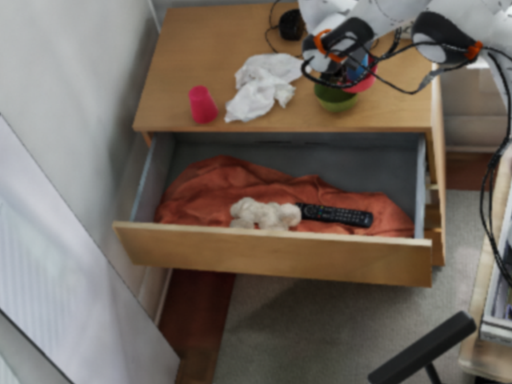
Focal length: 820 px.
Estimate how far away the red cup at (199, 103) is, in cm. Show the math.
Physical size: about 10.7 cm
Opposite edges: (192, 88), (209, 122)
Size in pixels = sqrt((209 - 192)^2 + (122 - 88)^2) = 38 px
Distance from the camera = focal length * physical size / size in pixels = 820 * 10.7 / 38 = 230.9 cm
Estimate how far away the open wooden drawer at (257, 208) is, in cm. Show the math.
Physical size: about 78.0 cm
Opposite edges: (132, 208), (423, 209)
Size in pixels = sqrt((423 - 132)^2 + (209 - 208)^2) = 291 px
Distance from the camera = focal length * physical size / size in pixels = 820 * 78.0 / 291 = 219.8 cm
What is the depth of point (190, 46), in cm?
247.1
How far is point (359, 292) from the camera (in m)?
2.628
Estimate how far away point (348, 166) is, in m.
2.322
